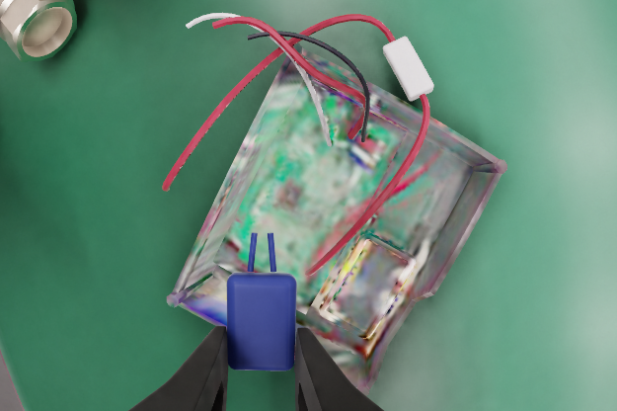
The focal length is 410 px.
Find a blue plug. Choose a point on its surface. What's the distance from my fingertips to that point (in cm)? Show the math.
Where the fingertips would meet: at (261, 344), depth ≈ 10.8 cm
Blue plug: at (269, 319), depth ≈ 10.2 cm
Ahead = object depth − fingertip depth = 10.2 − 10.8 = -0.6 cm
Right of the fingertips ≈ 0.2 cm
Down from the fingertips ≈ -0.9 cm
Straight-line distance = √(ahead² + right² + down²) = √((-0.6)² + 0.2² + (-0.9)²) = 1.1 cm
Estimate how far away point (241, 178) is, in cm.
13.2
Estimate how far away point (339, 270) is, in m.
0.150
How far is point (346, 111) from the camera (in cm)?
13.3
